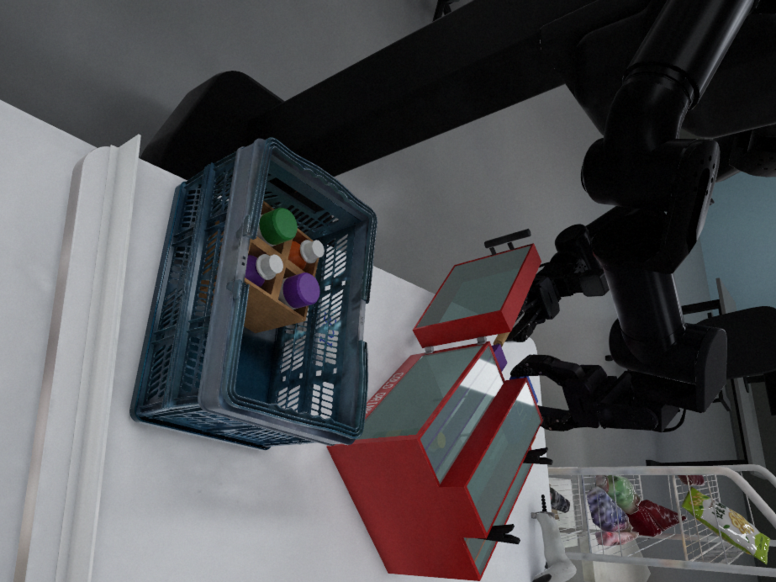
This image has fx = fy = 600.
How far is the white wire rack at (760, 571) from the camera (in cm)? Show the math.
True size ~ 27.9 cm
Opposite edges: (671, 465), (671, 567)
Size in the image = 567 - 465 = 102 px
Distance from the camera = focal length * true size / size in the image = 600 * 27.9 / 102 = 164.1 cm
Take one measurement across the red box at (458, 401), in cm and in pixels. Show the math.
True size ~ 29.0 cm
Opposite edges: (403, 362), (549, 465)
Size in the image = sqrt((549 - 403)**2 + (465 - 362)**2) = 179 px
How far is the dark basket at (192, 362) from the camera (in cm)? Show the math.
True size ~ 35.4 cm
Opposite edges: (240, 446), (300, 156)
Size in the image = sqrt((300 - 240)**2 + (446 - 156)**2) = 296 px
Distance from the camera = focal length * true size / size in the image = 600 * 35.4 / 296 = 71.8 cm
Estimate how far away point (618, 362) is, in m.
0.832
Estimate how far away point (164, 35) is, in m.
1.756
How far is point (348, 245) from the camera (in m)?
0.797
